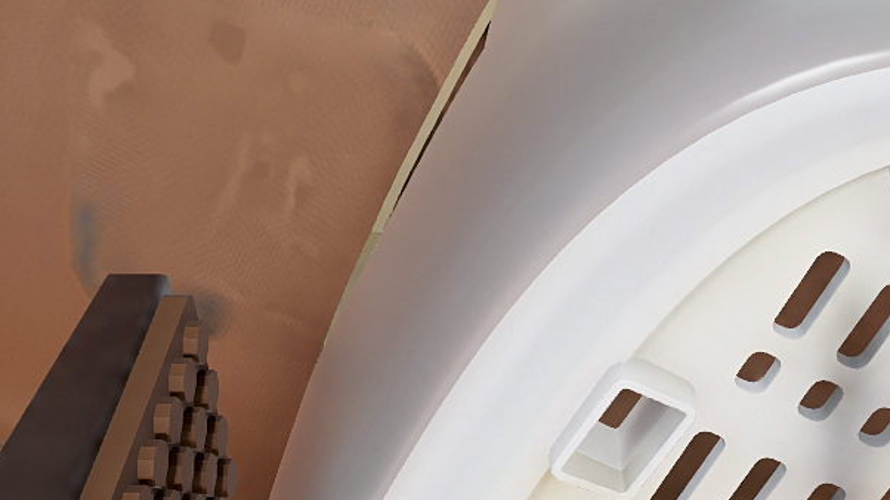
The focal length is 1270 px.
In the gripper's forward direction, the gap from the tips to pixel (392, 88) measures 18 cm.
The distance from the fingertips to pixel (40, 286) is 26 cm.
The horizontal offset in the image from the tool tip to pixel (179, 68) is 9 cm left.
